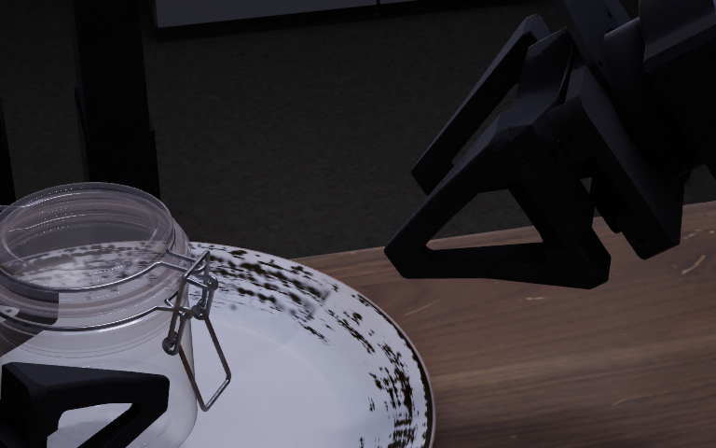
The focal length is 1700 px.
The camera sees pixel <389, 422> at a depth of 70.6 centimetres.
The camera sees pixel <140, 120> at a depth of 110.6 centimetres.
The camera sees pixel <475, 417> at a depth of 72.3 centimetres.
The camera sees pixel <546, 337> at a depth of 77.2 centimetres.
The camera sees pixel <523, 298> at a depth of 79.9 centimetres.
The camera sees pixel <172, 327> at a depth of 61.9 centimetres.
